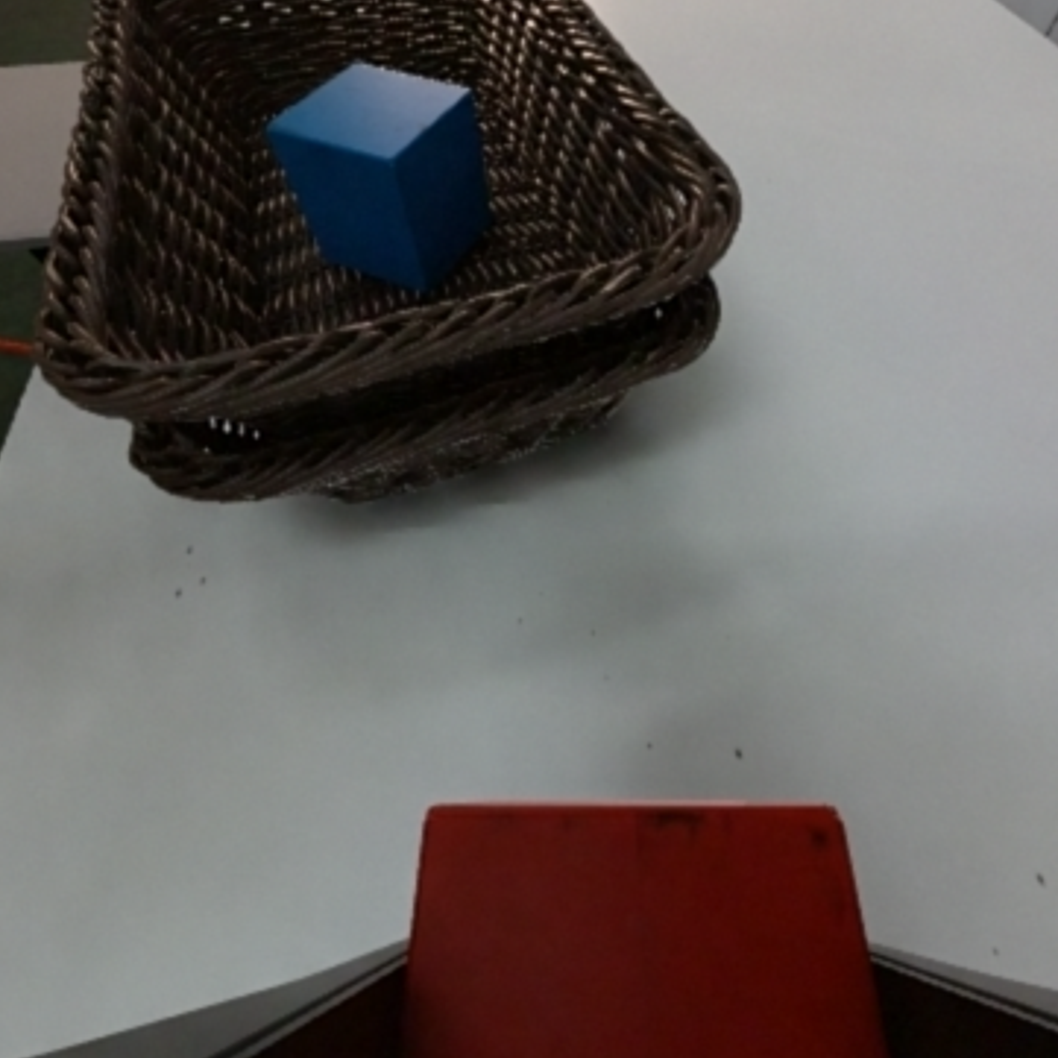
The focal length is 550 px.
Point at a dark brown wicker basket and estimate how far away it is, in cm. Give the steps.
Location: (279, 473)
Opposite edges: (158, 486), (709, 343)
Size in pixels = sqrt((709 - 158)^2 + (486 - 343)^2) = 569 px
Actual size ≈ 16.9 cm
Distance from the camera = focal length * actual size / size in pixels = 550 * 16.9 / 569 = 16.3 cm
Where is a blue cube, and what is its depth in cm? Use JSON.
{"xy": [414, 171], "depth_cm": 17.9}
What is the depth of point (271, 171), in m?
0.27
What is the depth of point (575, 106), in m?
0.23
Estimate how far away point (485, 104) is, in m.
0.30
